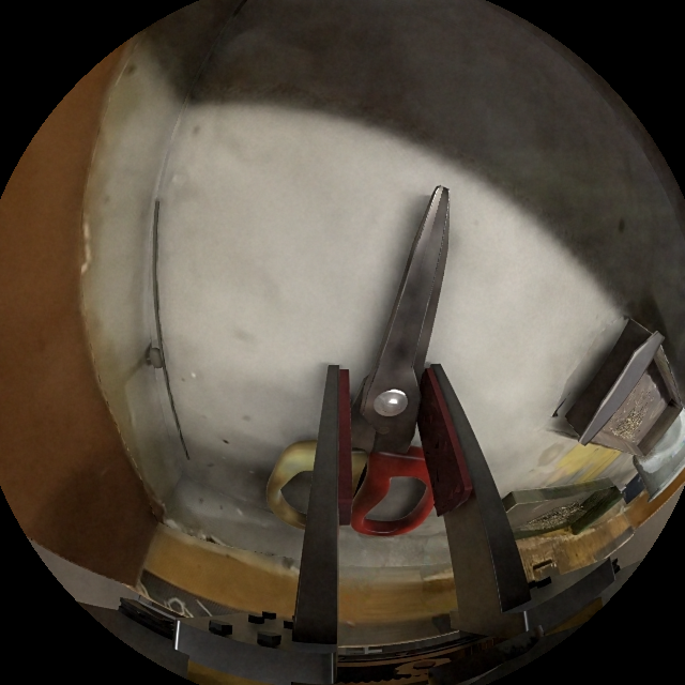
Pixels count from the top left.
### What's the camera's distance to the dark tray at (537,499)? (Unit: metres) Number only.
0.125

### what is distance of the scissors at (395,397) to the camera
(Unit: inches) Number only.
3.1

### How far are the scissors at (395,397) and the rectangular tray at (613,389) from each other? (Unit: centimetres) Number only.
9.8

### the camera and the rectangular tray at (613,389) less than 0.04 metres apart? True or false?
False.

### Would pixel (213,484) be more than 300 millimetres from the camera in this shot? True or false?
False.

